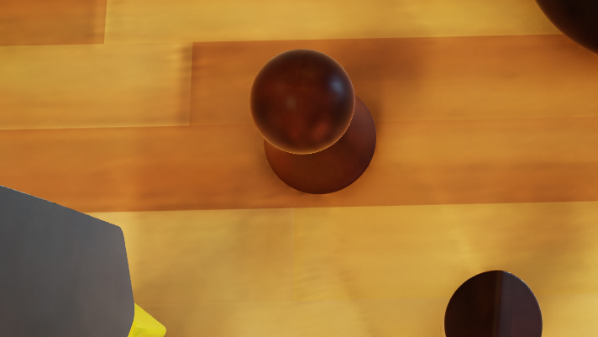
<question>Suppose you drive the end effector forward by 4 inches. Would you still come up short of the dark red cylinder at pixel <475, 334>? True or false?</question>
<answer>true</answer>
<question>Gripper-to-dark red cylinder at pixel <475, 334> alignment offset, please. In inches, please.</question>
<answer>right: 0.5 / down: 4.8</answer>
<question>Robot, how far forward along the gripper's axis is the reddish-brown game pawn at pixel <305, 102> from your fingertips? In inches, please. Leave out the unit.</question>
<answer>6.7</answer>
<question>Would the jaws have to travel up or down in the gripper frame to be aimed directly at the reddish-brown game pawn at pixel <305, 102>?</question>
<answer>down</answer>
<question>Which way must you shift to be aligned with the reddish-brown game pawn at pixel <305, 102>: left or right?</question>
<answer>left</answer>
